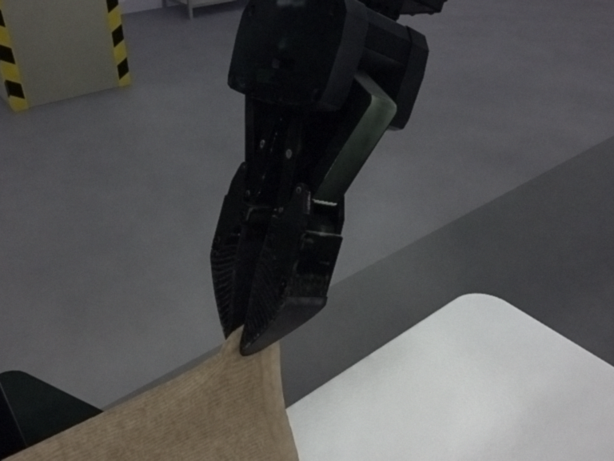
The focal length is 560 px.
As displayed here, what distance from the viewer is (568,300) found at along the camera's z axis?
1836 mm

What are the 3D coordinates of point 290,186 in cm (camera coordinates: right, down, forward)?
(-0.8, -2.0, 26.0)

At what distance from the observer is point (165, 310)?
1.724 meters

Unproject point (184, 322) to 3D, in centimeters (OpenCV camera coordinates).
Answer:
(-37.6, 28.2, 168.2)

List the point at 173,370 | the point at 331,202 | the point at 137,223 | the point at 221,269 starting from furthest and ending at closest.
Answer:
1. the point at 137,223
2. the point at 173,370
3. the point at 221,269
4. the point at 331,202

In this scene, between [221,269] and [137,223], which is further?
[137,223]

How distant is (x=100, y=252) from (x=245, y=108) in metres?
1.803

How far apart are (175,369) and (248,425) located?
51.00 inches

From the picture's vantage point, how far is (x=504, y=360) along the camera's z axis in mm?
557

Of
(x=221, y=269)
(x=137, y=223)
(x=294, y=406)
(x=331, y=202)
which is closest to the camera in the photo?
(x=331, y=202)

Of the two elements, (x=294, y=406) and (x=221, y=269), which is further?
(x=294, y=406)

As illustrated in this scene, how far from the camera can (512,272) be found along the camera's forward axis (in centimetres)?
194.3

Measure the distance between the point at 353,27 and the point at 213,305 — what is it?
1.589 meters

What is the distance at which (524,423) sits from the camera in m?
0.497

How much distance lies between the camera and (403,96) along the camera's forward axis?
10.04 inches

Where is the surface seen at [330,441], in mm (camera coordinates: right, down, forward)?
(20, 179, 475)

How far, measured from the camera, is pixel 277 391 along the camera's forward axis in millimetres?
316

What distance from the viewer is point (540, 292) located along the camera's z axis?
6.110 feet

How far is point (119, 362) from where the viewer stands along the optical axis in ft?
5.060

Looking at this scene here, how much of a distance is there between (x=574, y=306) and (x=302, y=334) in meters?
0.871

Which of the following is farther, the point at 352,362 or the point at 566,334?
the point at 566,334

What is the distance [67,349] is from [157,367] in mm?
281

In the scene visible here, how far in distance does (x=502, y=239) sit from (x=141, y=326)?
132.1 cm
